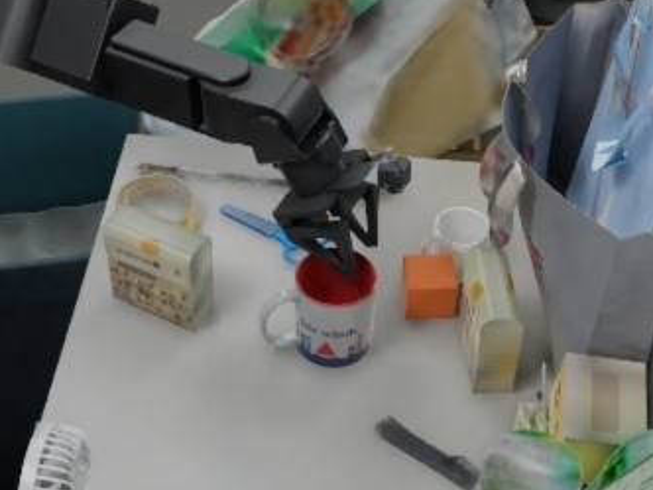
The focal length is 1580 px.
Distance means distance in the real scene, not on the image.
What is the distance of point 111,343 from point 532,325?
0.44 m

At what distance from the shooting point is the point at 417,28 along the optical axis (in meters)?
2.59

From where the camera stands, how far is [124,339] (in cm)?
163.0

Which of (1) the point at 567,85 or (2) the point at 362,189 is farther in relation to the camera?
(1) the point at 567,85

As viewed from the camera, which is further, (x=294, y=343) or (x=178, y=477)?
(x=294, y=343)

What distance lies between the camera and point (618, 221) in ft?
5.12

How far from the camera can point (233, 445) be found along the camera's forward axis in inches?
60.53

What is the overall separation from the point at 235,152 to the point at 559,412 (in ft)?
1.81

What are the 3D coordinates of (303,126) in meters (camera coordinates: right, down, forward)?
(-0.021, -0.111, 1.500)

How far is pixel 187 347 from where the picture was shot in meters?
1.63

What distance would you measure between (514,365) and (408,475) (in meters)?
0.16

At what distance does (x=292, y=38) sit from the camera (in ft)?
7.87

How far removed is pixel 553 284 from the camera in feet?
5.01

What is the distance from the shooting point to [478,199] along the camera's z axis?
5.893ft

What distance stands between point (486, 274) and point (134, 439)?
0.38m

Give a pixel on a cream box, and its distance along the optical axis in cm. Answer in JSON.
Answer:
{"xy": [164, 272], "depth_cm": 158.8}

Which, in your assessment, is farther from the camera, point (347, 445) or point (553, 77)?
point (553, 77)

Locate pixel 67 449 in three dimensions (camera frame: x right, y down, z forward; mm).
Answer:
(-217, 171, 1317)
